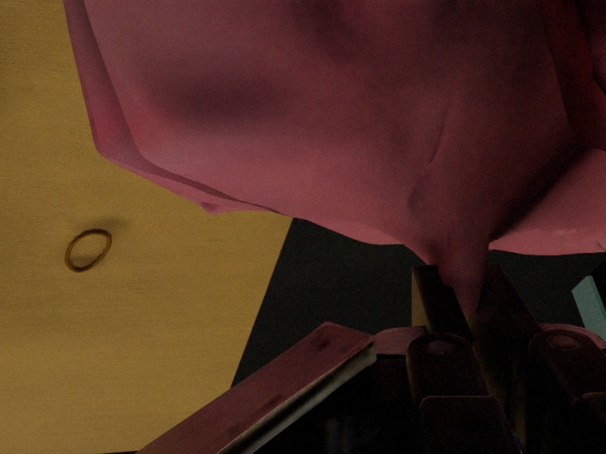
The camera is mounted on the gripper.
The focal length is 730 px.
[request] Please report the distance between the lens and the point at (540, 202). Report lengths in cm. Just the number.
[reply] 16.3
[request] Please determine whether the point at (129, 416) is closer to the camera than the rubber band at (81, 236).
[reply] No.
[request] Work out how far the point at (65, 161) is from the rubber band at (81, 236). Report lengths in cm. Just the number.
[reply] 7.6
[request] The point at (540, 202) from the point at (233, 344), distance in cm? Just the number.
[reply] 52.7
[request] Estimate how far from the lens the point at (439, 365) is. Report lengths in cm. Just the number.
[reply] 12.1
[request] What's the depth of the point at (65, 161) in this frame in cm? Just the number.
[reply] 41.1
